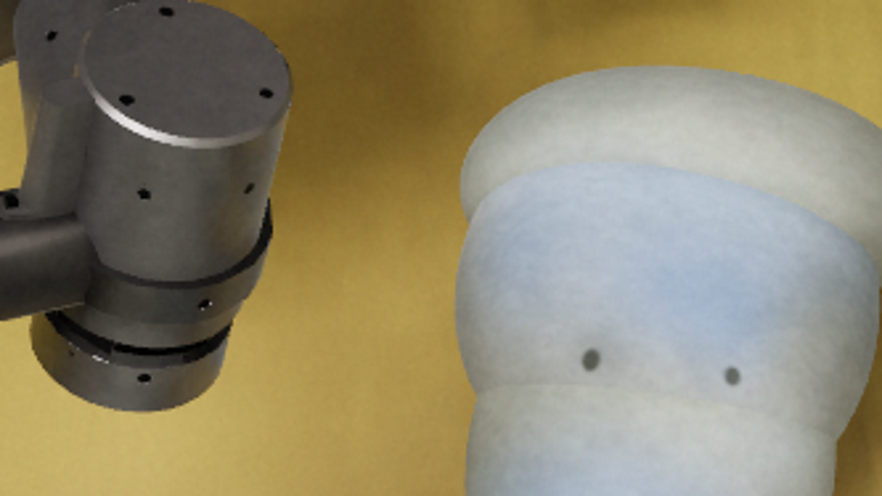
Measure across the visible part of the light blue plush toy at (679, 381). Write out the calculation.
Actual span: about 12.2 cm
Edge pixels: (455, 305), (839, 436)
Apparent span = sqrt((839 - 455)^2 + (436 - 305)^2) = 406 px
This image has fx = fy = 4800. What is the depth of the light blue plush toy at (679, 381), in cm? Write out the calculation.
Distance = focal length * actual span / apparent span = 4800 * 12.2 / 406 = 144.2 cm
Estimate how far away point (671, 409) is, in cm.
139.3
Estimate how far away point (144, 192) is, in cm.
117.4
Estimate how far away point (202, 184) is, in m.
1.17
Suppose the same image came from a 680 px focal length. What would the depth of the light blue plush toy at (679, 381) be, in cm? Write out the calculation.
Distance = focal length * actual span / apparent span = 680 * 12.2 / 406 = 20.4 cm
